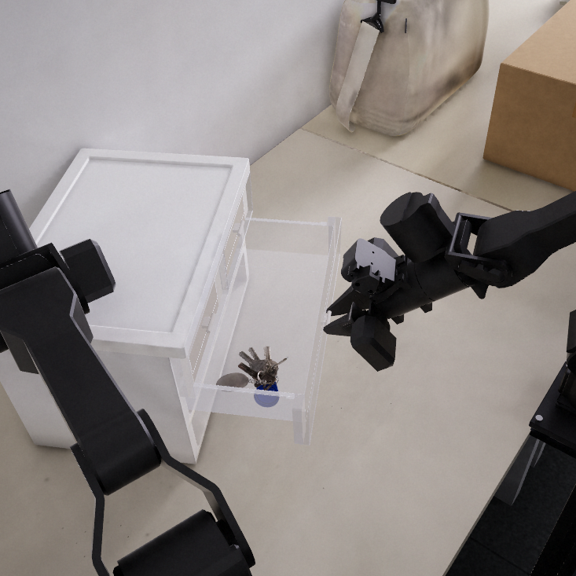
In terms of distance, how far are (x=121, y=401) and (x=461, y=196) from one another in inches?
37.75

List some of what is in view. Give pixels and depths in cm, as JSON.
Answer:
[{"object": "bag", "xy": [423, 24], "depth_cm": 129.6}, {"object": "keys", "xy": [262, 380], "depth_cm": 86.7}]

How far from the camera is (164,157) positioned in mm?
979

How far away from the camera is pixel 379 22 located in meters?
1.301

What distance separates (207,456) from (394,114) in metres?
0.792

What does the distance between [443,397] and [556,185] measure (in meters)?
0.545

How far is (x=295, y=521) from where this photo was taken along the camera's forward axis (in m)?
0.839

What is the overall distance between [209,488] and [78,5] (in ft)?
2.373

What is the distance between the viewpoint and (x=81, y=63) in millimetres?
946

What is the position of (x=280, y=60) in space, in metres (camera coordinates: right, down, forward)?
(-0.015, -0.426, 1.301)

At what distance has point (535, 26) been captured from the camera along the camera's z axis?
173.3 cm

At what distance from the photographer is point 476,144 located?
1.382 metres

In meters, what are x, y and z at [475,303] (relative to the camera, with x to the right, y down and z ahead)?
(0.292, 0.024, 1.078)

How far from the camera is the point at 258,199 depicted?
1284 mm

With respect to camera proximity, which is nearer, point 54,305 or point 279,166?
point 54,305

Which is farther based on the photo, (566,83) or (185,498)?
(566,83)

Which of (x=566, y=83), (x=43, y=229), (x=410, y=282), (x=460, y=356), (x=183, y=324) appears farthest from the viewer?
(x=566, y=83)

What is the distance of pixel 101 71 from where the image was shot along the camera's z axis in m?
0.979
